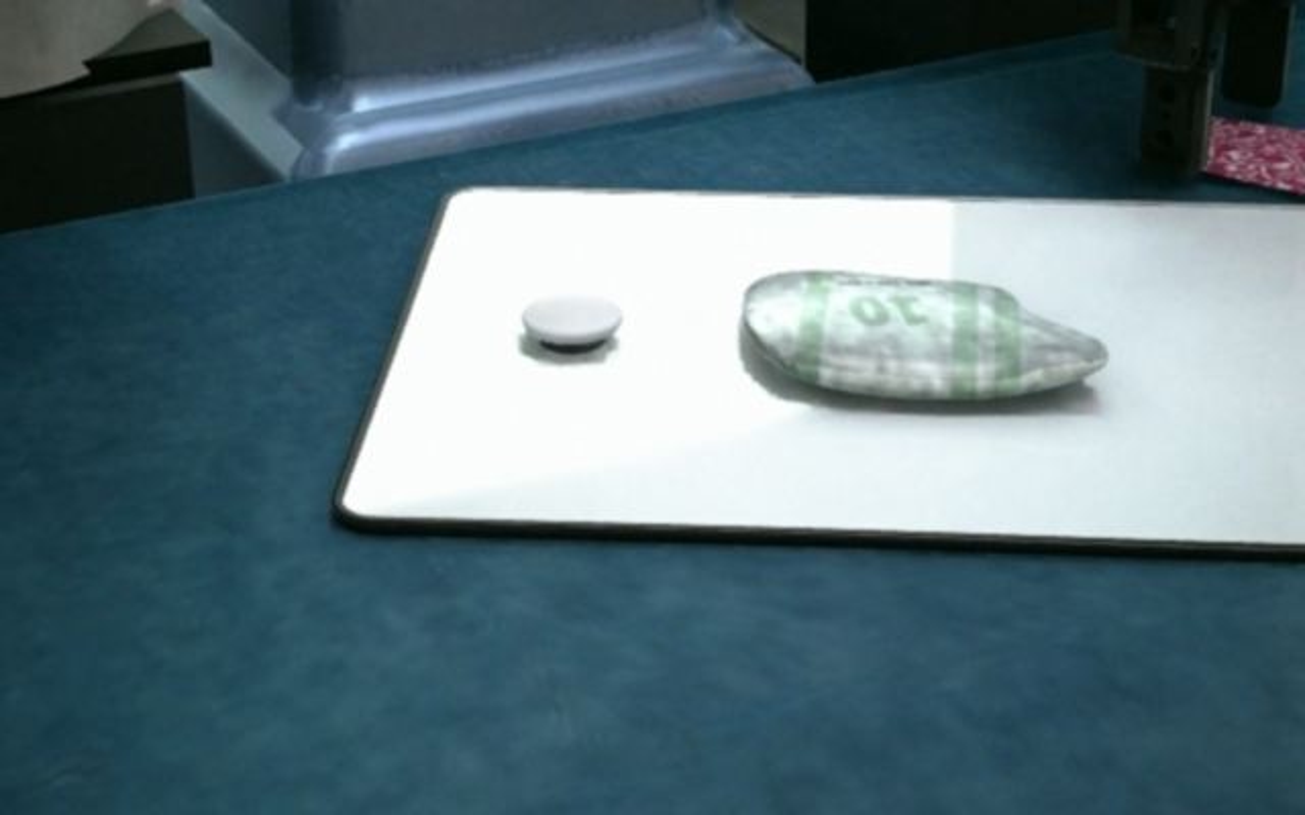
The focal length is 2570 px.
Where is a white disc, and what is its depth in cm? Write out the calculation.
Location: (596, 320)
Endpoints: (522, 323), (621, 323)
Size in pixels = 621 - 522 = 99 px
Actual size: about 2.9 cm
Depth = focal length * actual size / size in pixels = 2570 * 2.9 / 99 = 75.3 cm
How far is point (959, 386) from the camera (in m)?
0.703
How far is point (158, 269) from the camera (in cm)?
81.0
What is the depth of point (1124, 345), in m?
0.744
